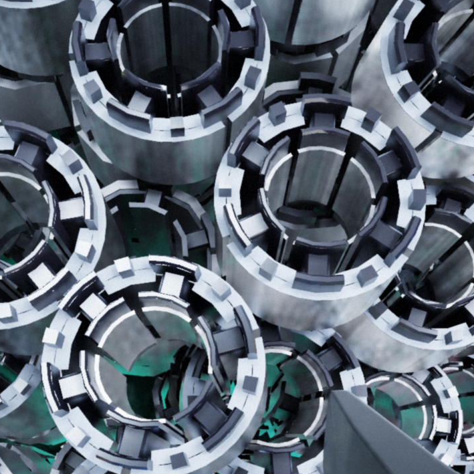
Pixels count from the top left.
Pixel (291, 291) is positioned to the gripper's right.
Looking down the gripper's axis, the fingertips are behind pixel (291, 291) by 2.4 centimeters.
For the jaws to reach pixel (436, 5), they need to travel 5.1 centimeters right, 5.1 centimeters up and 6.1 centimeters forward.
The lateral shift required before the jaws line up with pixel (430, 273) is 6.5 centimeters right.
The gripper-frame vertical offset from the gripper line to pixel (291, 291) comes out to 1.0 centimeters up.
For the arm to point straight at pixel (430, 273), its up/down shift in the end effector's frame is 1.7 centimeters down.
